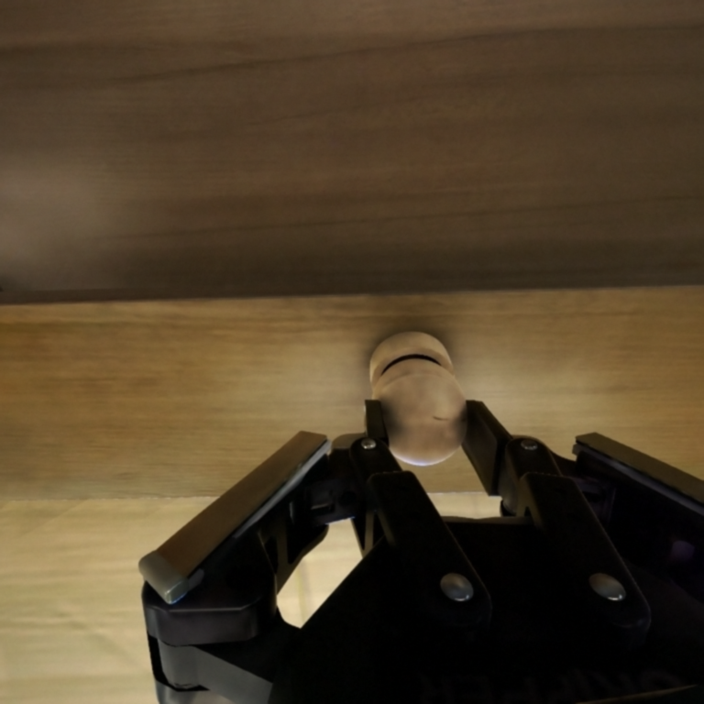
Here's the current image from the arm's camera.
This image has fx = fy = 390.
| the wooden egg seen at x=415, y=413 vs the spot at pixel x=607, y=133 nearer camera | wooden egg seen at x=415, y=413 |
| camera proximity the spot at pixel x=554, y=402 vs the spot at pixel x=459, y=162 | spot at pixel x=554, y=402 |
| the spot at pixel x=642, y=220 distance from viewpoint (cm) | 29.1 |
